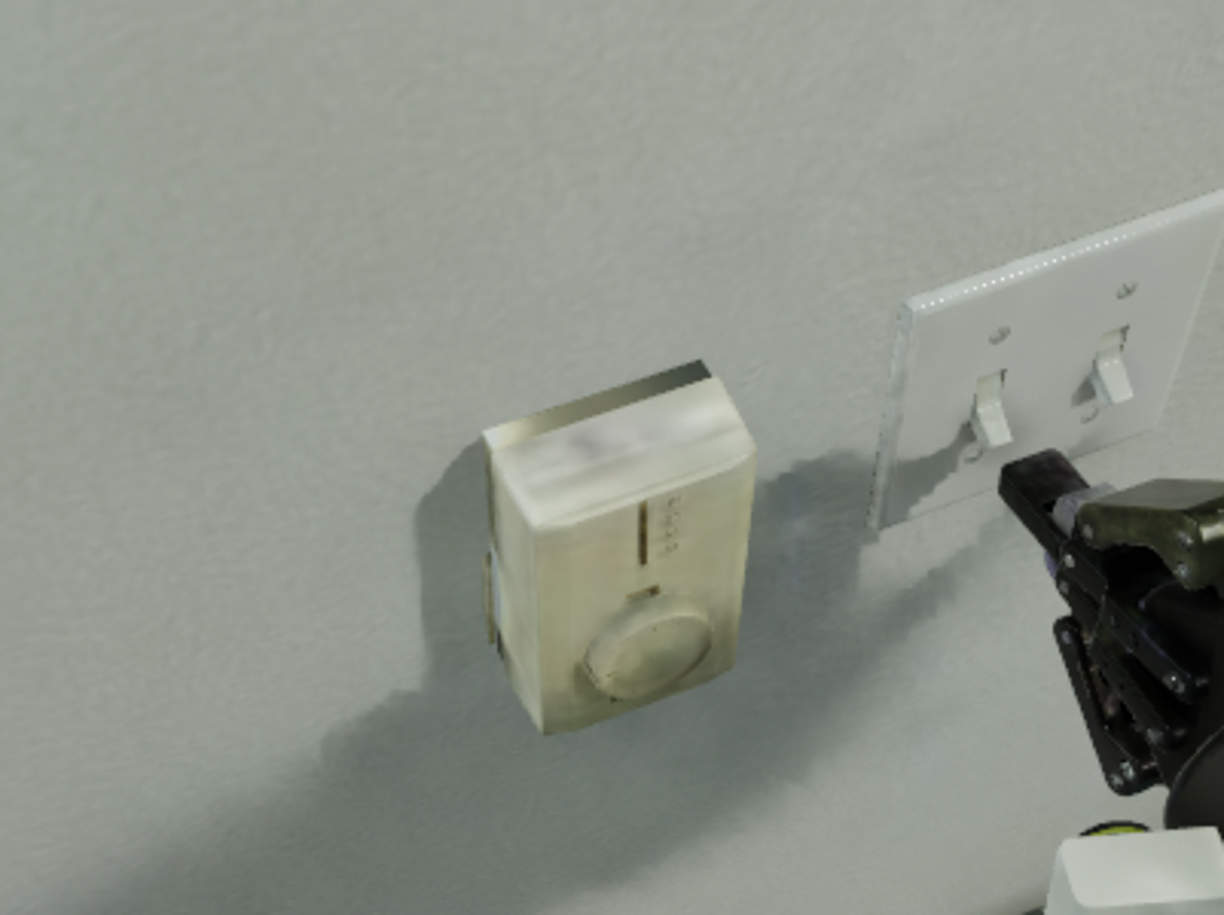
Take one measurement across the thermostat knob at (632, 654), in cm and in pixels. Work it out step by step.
True size ≈ 4.0 cm
Endpoints: (589, 676), (707, 617)
Size in the image = √((707 - 589)² + (676 - 617)²) = 132 px
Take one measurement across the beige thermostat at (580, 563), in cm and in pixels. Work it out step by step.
True size ≈ 9.0 cm
Endpoints: (482, 595), (750, 508)
Size in the image = √((750 - 482)² + (595 - 508)²) = 282 px
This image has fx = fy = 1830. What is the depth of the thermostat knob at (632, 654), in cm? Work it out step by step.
Depth = focal length · true size / size in the image = 1830 · 4.0 / 132 = 55.5 cm
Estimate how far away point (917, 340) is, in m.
0.566
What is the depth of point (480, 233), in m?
0.474
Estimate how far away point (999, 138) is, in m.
0.517
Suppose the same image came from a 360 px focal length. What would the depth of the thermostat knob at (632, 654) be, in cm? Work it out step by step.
Depth = focal length · true size / size in the image = 360 · 4.0 / 132 = 10.9 cm
